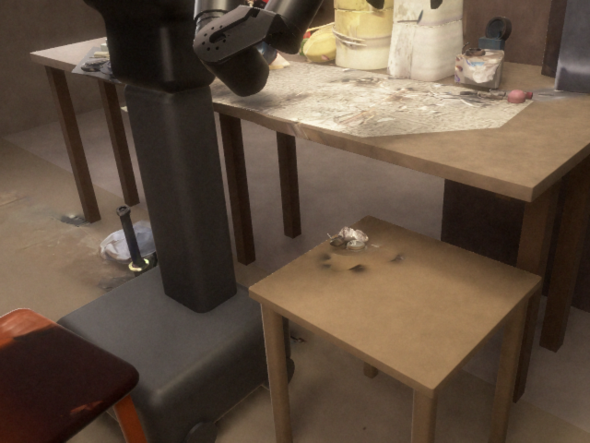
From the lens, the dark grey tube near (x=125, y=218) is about 1.8 metres away.
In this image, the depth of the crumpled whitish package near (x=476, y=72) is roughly 1.4 metres.
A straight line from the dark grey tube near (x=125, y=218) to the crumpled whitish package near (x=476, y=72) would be 1.1 metres long.
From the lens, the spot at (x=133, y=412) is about 1.1 metres away.
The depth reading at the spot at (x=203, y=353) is 1.4 metres.
